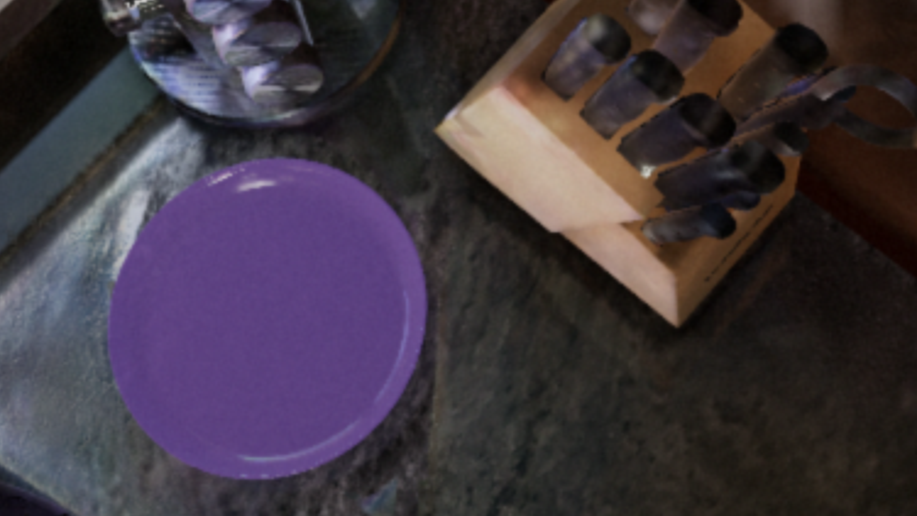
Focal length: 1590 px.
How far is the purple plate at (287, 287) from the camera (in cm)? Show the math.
Real span ≈ 18.8 cm
Edge pixels: (149, 437), (385, 200)
Span in pixels = √((385 − 149)² + (437 − 200)²) = 334 px
Distance = focal length × real span / span in pixels = 1590 × 18.8 / 334 = 89.5 cm
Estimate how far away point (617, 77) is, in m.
0.637
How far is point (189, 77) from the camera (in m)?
0.974
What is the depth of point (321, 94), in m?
0.956
